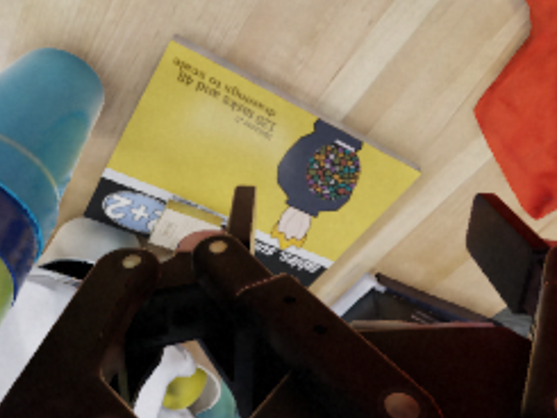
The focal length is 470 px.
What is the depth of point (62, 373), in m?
0.073
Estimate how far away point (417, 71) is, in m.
0.355
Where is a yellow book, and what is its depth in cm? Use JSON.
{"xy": [194, 132], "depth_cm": 36.7}
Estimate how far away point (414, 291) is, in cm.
49.8
